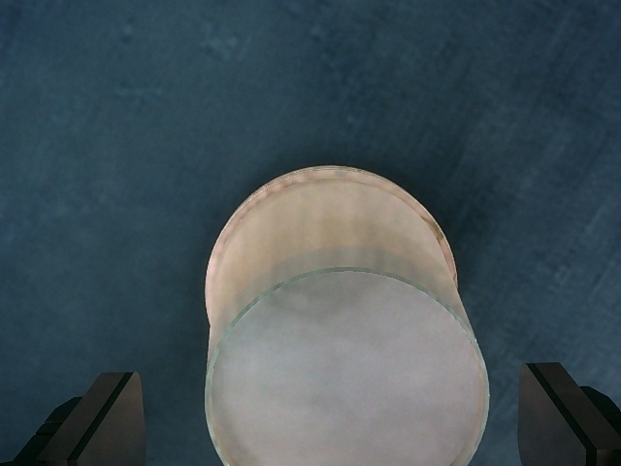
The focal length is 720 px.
If you measured straight from point 390,208 to point 176,239 with a ruler, what would you get? Reply in plain English. approx 72 millimeters
Which of the two, point 340,76 or point 245,346, is further from the camera? Reply in plain English. I think point 340,76.
Which one is deeper in the image, point 176,239 or point 332,360? Reply in plain English. Looks like point 176,239.
Now determine: point 30,214 or point 390,208, which is farther from the camera? Reply in plain English. Point 30,214 is further.
Guess how far point 168,133 is from the lens. Reply in plain English. About 211 millimeters from the camera.
Please determine how far apart point 245,346 and point 340,76 are. Reply in plain English. About 100 millimeters.
